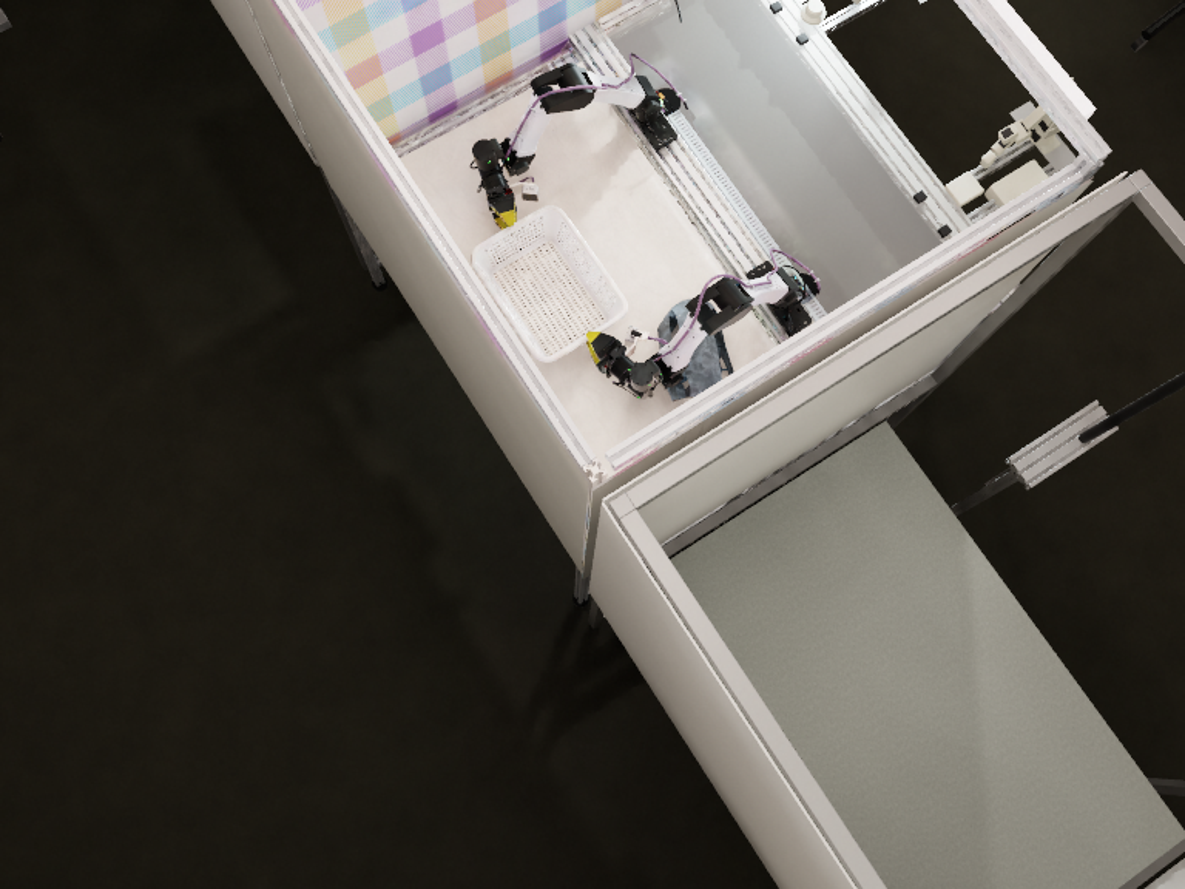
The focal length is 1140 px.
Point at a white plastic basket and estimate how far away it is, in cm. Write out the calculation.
Position in the image: (536, 348)
Edge pixels: (504, 313), (593, 252)
Size in the image = sqrt((593 - 504)^2 + (313 - 252)^2) = 108 px
Real size: about 26.9 cm
Distance from the camera = focal length * real size / size in the image = 1140 * 26.9 / 108 = 283.9 cm
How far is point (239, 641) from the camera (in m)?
3.387
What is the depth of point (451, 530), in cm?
348.6
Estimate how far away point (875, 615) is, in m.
2.688
